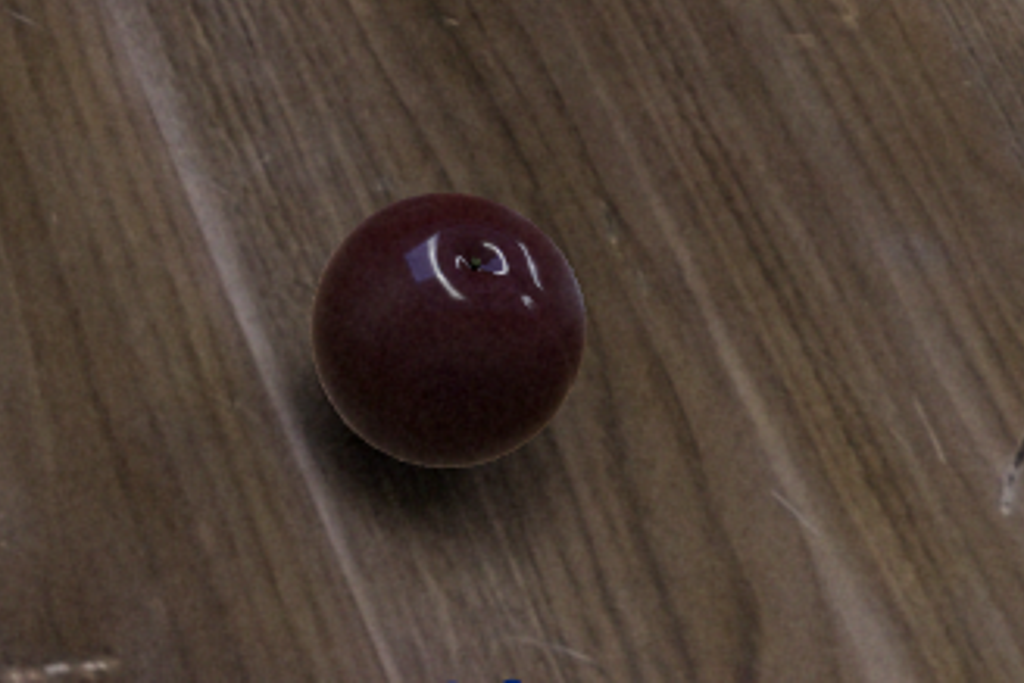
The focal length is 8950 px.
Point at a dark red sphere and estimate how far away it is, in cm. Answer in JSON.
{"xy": [469, 332], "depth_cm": 176.0}
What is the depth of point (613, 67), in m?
1.92
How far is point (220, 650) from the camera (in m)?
1.73
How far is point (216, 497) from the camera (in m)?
1.77
